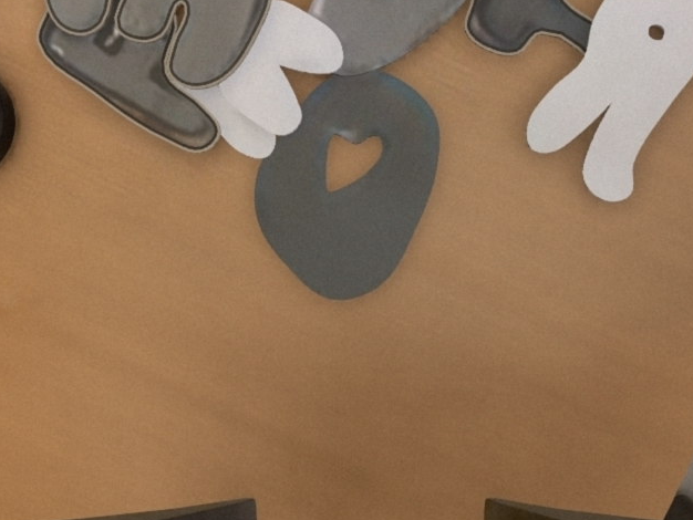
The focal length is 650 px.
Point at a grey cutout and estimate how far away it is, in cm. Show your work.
Position in the image: (379, 226)
Edges: (290, 269), (415, 90)
Size in the image = sqrt((415 - 290)^2 + (269 - 90)^2) = 218 px
Physical size: about 6.6 cm
Depth = focal length * physical size / size in the image = 650 * 6.6 / 218 = 19.7 cm
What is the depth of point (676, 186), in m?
0.20
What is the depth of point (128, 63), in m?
0.20
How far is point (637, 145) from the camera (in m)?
0.19
